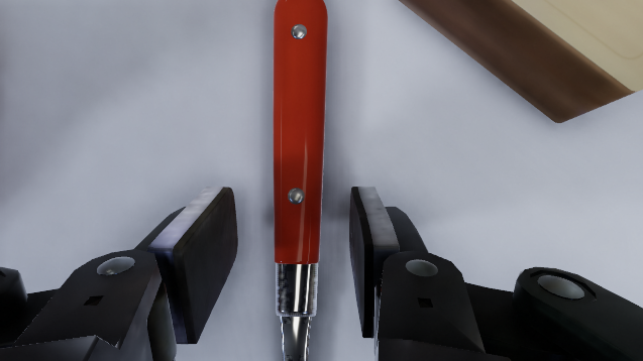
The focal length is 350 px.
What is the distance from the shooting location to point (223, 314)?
0.361 ft

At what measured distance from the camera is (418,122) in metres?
0.116

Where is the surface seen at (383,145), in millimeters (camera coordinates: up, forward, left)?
(12, 115, -20)

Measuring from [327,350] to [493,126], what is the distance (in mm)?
90

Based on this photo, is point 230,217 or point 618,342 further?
point 230,217

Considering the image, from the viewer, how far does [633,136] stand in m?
0.115

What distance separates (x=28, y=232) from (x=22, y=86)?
50 mm

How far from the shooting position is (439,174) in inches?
4.50

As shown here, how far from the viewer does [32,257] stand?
0.113m

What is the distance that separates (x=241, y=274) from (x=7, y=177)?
0.084 meters

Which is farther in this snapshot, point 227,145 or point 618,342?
point 227,145

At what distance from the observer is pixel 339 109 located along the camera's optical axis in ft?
0.383

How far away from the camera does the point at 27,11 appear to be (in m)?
0.122

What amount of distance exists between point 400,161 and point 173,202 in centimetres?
7.6

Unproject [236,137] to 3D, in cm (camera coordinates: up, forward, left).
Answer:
(1.4, 11.6, 2.8)

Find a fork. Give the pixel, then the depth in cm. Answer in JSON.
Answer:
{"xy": [301, 248], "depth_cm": 10.0}

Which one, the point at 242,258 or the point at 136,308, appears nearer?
the point at 136,308

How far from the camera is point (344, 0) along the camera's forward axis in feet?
0.397
